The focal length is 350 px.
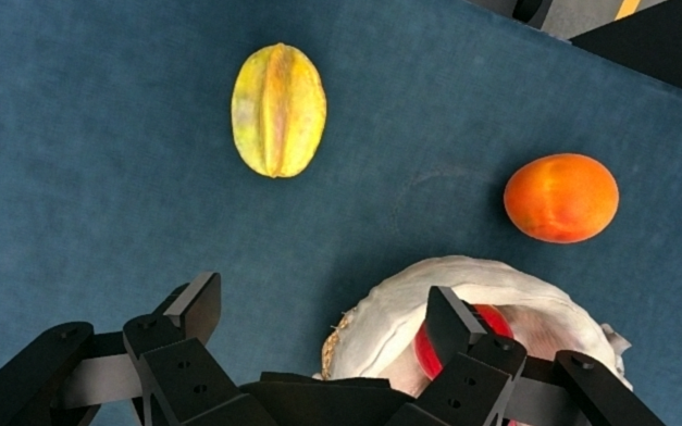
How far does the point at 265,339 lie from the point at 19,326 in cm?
22.8

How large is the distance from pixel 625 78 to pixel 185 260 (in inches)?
16.93

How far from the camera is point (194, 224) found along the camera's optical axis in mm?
310

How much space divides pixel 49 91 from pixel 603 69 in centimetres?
47.2

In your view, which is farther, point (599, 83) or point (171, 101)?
point (599, 83)

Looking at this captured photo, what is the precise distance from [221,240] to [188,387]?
26.2 cm

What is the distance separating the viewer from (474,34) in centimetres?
30.8

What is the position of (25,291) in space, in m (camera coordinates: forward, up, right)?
(0.304, -0.072, -0.288)

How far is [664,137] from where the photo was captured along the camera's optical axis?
0.34 meters

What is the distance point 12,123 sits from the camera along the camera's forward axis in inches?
10.92

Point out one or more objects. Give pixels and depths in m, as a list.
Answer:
- orange fruit (554, 214): 0.276 m
- yellow star fruit (293, 129): 0.255 m

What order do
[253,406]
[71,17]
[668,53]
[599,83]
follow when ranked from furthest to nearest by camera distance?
[668,53] → [599,83] → [71,17] → [253,406]

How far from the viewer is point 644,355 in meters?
0.39

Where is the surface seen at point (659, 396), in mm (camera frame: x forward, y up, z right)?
(405, -205, 354)

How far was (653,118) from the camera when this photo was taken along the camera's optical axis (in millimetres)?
341

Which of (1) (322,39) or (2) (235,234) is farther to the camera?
(2) (235,234)

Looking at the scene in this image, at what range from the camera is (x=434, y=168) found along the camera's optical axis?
0.33 m

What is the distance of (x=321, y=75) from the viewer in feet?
0.98
